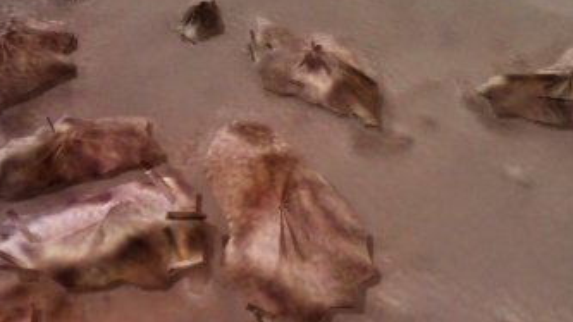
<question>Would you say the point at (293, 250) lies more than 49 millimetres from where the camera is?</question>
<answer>yes</answer>
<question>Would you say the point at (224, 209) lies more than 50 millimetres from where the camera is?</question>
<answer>yes</answer>
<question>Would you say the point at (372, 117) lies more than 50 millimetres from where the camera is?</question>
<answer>yes</answer>
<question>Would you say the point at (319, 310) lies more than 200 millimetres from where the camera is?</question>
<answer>no</answer>
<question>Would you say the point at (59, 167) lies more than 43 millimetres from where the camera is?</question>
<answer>yes</answer>
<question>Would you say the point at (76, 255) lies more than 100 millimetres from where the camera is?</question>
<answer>no</answer>
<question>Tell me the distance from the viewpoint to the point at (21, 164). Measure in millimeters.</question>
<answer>96 millimetres</answer>
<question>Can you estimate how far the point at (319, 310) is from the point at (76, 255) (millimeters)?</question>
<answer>37 millimetres</answer>
